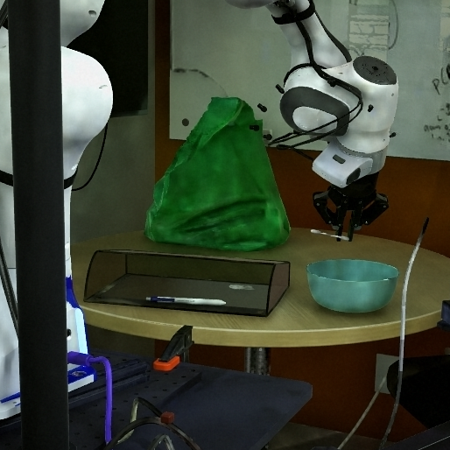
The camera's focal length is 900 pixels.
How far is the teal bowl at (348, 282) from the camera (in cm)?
160.3
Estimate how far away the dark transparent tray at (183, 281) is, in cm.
163.0
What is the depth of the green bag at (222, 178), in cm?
206.6
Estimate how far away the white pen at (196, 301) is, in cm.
161.8
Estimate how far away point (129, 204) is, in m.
2.59
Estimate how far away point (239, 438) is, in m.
1.01
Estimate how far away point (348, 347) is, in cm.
258.2
